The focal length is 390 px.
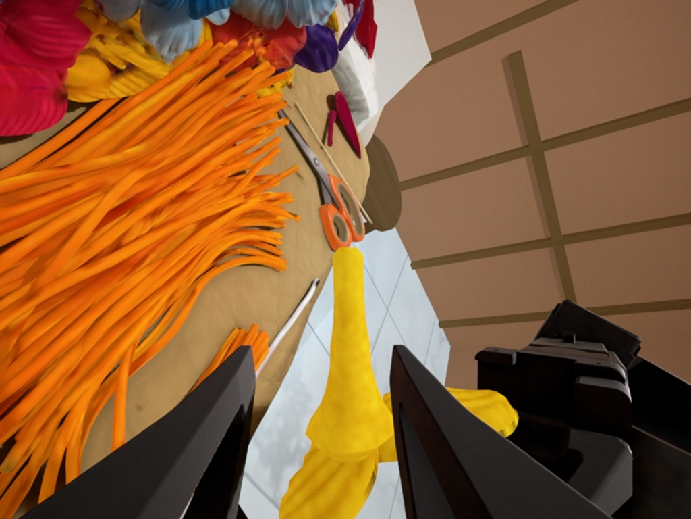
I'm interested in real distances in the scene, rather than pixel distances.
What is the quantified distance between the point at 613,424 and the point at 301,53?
1.193 feet

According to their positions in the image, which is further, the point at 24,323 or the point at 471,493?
the point at 24,323

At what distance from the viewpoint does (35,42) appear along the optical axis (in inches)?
7.92

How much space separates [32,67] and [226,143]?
4.68 inches

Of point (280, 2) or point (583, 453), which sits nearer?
point (583, 453)

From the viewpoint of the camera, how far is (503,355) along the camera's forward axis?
0.198 m

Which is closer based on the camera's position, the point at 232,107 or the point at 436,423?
the point at 436,423

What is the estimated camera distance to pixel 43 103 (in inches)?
8.71

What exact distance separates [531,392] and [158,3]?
278mm

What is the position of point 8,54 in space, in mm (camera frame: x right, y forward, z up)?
(-174, 203, 106)

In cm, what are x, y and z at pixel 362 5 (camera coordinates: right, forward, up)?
(1.7, 37.8, 24.3)

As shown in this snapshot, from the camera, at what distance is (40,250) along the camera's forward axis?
7.66 inches

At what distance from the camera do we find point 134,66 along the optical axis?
0.925 ft

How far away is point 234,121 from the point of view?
12.12 inches

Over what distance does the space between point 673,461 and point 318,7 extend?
0.366 m

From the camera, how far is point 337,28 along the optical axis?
391 mm

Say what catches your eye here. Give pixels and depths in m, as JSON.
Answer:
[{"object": "magenta petal", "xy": [347, 124], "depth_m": 0.578}, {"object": "orange strands", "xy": [41, 296], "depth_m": 0.182}, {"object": "yellow flower", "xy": [364, 442], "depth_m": 0.114}, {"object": "orange handled scissors", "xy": [347, 224], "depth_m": 0.530}]

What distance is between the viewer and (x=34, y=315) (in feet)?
0.635
